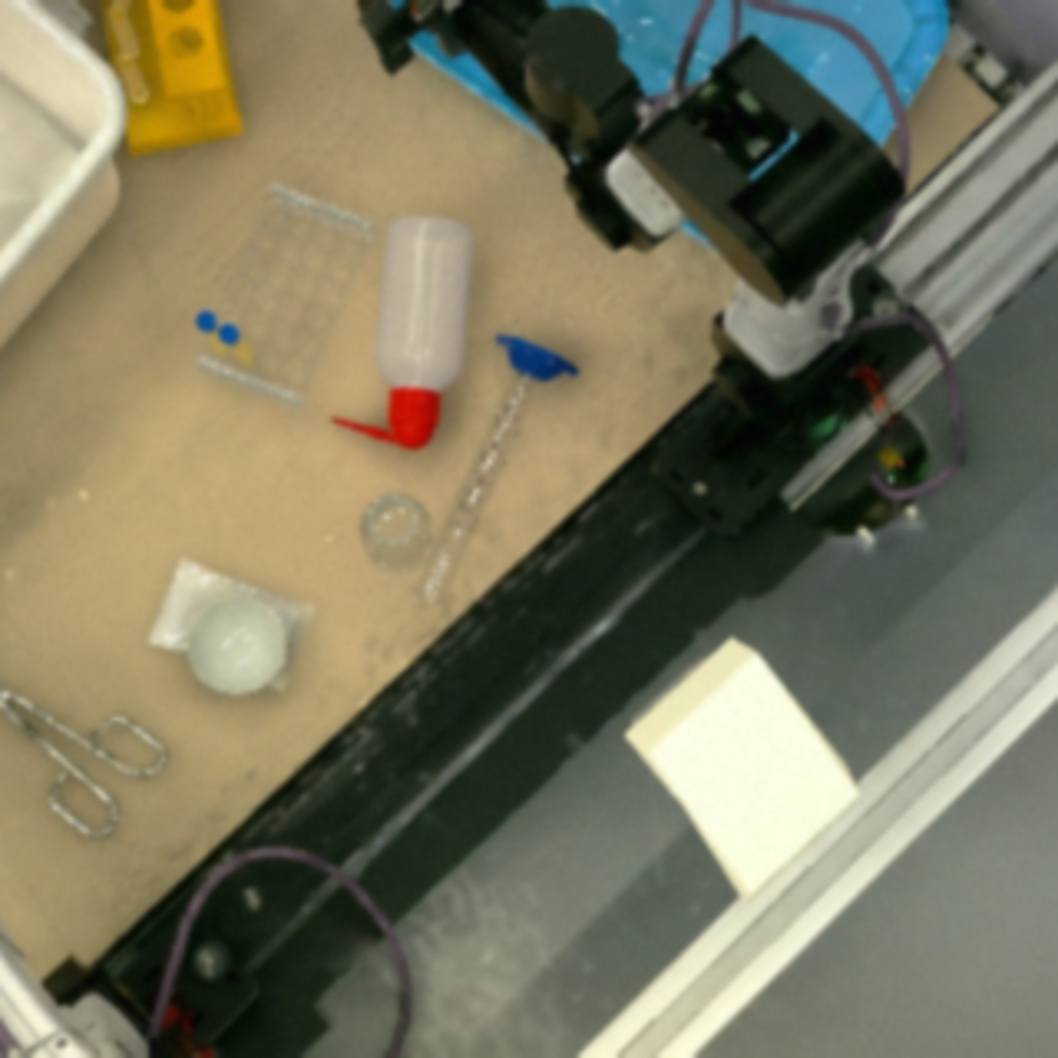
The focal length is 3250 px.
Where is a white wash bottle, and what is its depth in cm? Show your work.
Location: (431, 295)
Edges: (415, 386), (432, 215)
Apparent span = sqrt((432 - 415)**2 + (386 - 215)**2) = 172 px
True span ~ 11.2 cm
Distance from the camera = focal length * true span / apparent span = 3250 * 11.2 / 172 = 211.6 cm
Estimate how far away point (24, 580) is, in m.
2.13
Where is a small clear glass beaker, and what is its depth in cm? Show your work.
Location: (408, 537)
Edges: (361, 533), (433, 533)
Apparent span = 433 - 361 = 72 px
True span ~ 4.6 cm
Distance from the camera = focal length * true span / apparent span = 3250 * 4.6 / 72 = 207.6 cm
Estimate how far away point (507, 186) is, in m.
2.17
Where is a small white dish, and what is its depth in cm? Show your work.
Location: (223, 659)
Edges: (185, 644), (287, 644)
Apparent span = 287 - 185 = 102 px
True span ~ 6.6 cm
Distance from the camera = focal length * true span / apparent span = 3250 * 6.6 / 102 = 210.3 cm
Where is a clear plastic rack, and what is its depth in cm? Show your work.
Location: (285, 302)
Edges: (245, 389), (326, 202)
Apparent span = sqrt((326 - 245)**2 + (389 - 202)**2) = 204 px
True span ~ 13.5 cm
Distance from the camera = focal length * true span / apparent span = 3250 * 13.5 / 204 = 215.1 cm
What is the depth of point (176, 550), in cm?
212.9
